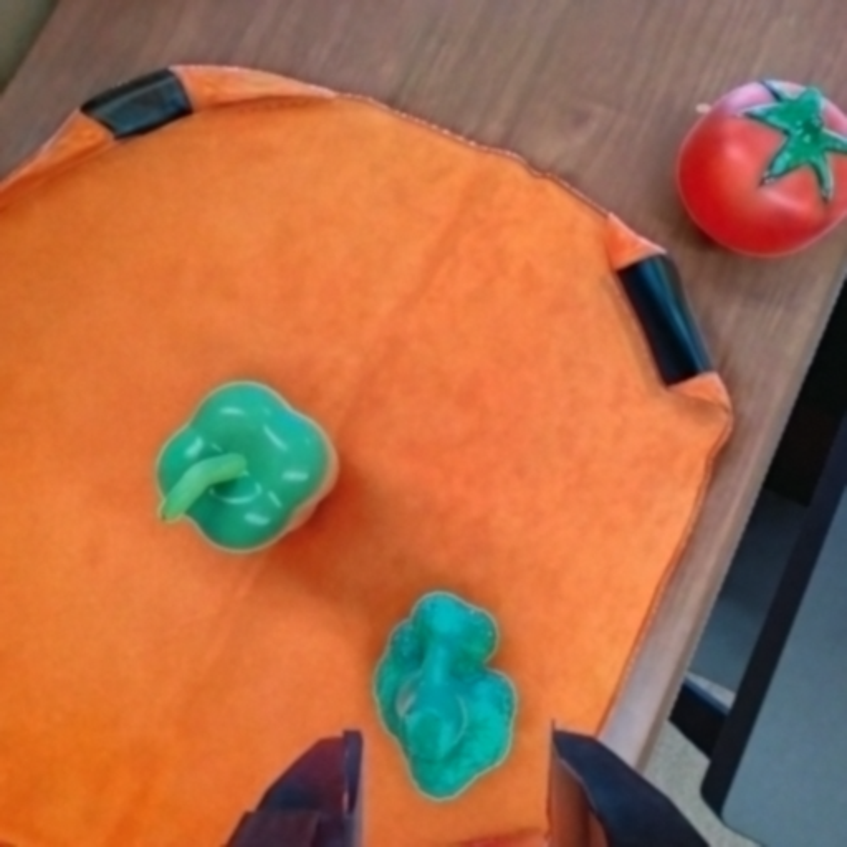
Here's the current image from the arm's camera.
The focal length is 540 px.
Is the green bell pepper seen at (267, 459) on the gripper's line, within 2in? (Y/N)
N
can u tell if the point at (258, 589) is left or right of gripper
left
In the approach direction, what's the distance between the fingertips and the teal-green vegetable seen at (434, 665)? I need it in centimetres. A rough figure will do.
3cm
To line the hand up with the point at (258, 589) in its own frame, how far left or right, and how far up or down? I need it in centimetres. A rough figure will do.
left 7cm and up 3cm
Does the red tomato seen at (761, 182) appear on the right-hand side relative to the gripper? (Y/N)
Y
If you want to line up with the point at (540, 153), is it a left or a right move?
right
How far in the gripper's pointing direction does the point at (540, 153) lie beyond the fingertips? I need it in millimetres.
70mm
